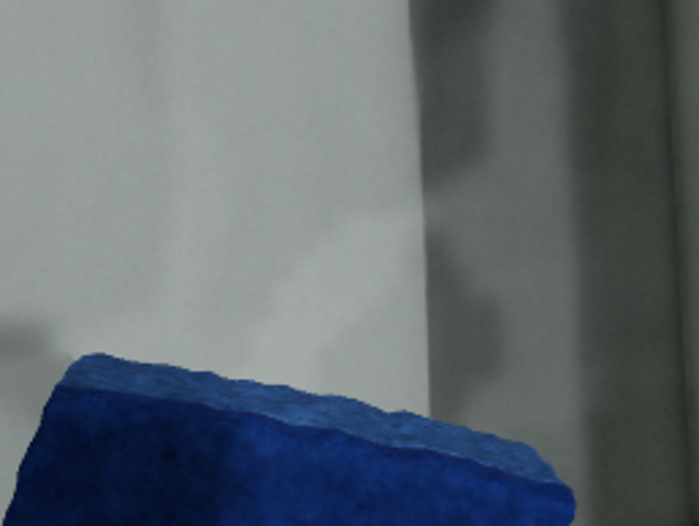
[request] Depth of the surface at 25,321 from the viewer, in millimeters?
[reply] It's roughly 246 millimeters from the lens.
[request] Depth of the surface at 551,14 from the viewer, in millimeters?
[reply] It's roughly 389 millimeters from the lens.
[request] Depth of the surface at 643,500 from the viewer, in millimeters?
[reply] It's roughly 449 millimeters from the lens.
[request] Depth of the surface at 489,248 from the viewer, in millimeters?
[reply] It's roughly 370 millimeters from the lens.
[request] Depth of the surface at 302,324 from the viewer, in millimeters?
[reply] It's roughly 310 millimeters from the lens.
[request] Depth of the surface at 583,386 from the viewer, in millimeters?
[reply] It's roughly 415 millimeters from the lens.
